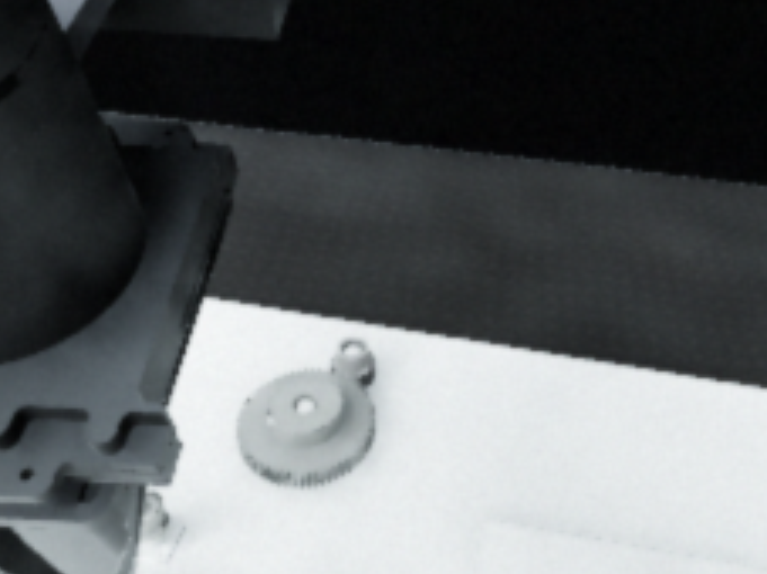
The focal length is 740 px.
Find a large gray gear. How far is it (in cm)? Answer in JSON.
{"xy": [319, 433], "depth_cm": 32.3}
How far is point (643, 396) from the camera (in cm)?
37.6
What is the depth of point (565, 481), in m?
0.333
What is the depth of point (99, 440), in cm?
13.5
